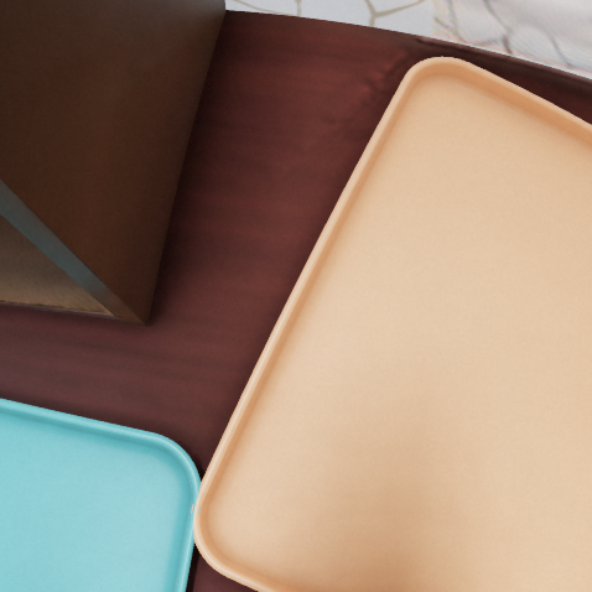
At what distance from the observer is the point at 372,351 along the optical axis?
11.41 inches

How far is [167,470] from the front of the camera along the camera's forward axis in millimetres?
274

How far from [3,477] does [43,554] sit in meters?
0.043

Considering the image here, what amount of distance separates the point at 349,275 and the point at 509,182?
0.103 metres

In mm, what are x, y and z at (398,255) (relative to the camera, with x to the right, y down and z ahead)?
(50, -20, 303)

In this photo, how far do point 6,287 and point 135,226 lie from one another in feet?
0.282

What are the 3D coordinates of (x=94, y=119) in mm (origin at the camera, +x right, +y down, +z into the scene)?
(-65, -59, 192)

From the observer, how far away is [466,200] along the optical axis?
31.3 centimetres

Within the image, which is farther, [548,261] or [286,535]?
[548,261]

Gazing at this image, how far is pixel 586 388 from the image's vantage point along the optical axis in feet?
0.938

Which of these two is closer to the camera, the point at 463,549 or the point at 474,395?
the point at 463,549

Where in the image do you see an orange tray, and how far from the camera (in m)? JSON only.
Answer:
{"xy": [508, 441], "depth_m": 0.278}

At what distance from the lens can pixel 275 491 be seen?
0.271 meters

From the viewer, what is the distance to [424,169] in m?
0.317

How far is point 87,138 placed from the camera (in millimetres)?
189

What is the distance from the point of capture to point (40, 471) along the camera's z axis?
27.3 centimetres

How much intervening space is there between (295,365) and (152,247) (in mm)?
87
